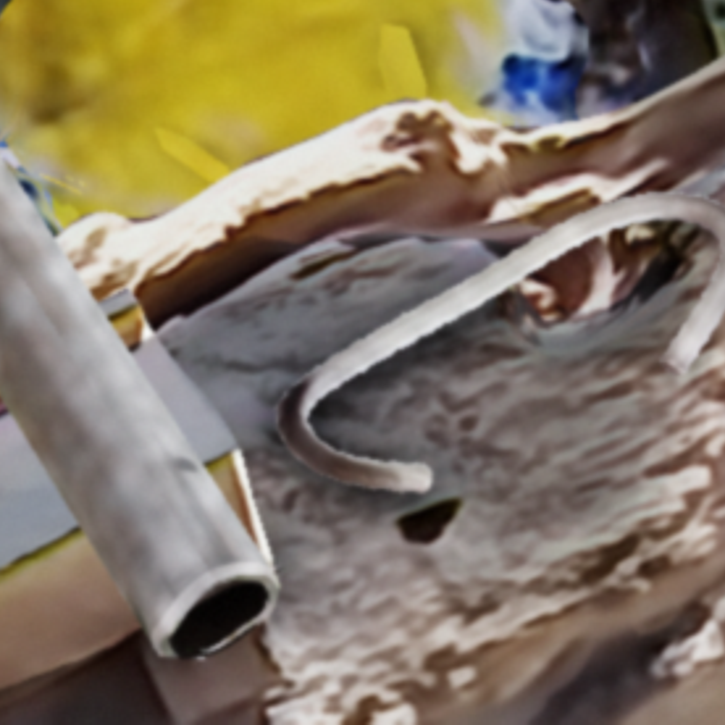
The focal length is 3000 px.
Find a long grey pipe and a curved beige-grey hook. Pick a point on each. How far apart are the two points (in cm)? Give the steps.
Long grey pipe: at (161, 545), depth ≈ 57.7 cm
Curved beige-grey hook: at (702, 327), depth ≈ 81.4 cm
Difference across the image ≈ 13.9 cm
Depth difference = 81.4 − 57.7 = 23.7 cm
Straight-line distance = √(difference across the image² + depth difference²) = √(13.9² + 23.7²) = 27.5 cm
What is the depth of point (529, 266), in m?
0.83
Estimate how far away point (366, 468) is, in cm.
79.1
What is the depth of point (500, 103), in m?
1.40
